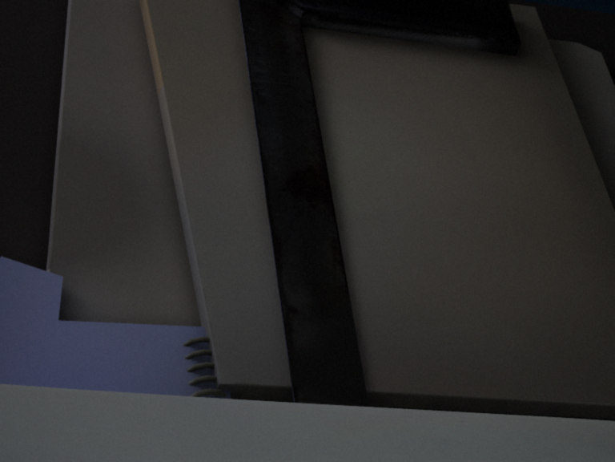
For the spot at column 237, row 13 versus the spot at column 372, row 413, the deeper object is the spot at column 237, row 13.
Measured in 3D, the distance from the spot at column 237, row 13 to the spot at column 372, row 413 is 522 mm.
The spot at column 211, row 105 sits 1007 mm from the camera.
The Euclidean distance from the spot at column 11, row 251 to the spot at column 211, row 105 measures 149 mm.
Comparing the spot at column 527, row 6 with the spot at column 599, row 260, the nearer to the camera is the spot at column 599, row 260.
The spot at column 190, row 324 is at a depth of 898 mm.
